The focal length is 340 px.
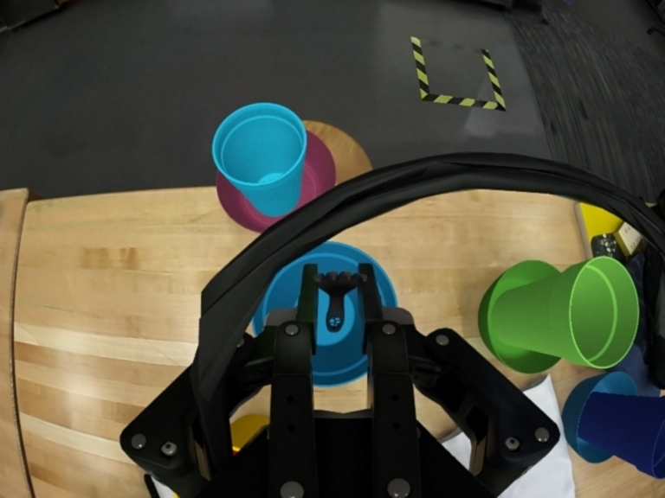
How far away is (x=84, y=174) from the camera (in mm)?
1406

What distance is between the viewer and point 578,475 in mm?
310

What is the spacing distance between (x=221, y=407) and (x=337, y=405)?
0.935ft

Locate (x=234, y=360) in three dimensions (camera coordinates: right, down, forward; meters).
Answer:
(-0.032, 0.036, 0.104)

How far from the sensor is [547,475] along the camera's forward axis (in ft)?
1.018

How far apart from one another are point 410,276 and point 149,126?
1.629 meters

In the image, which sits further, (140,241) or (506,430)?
(140,241)

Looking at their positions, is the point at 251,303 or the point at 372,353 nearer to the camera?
the point at 251,303

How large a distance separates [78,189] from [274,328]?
5.988 ft

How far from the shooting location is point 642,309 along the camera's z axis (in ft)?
1.062

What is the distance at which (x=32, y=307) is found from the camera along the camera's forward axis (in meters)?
0.332

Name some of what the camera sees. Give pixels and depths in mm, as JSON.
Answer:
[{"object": "light blue cup", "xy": [246, 153], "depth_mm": 309}, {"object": "black utensil", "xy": [344, 282], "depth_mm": 176}, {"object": "light green cup", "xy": [556, 309], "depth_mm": 218}]

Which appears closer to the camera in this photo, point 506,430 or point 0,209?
point 506,430

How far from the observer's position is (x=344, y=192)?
6.8cm

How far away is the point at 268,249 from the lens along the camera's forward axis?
6.8 cm

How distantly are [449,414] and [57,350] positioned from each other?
1.488 ft

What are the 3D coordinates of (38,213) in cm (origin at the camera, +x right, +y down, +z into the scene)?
(-41.7, -5.0, 35.8)

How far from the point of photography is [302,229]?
6.8 cm
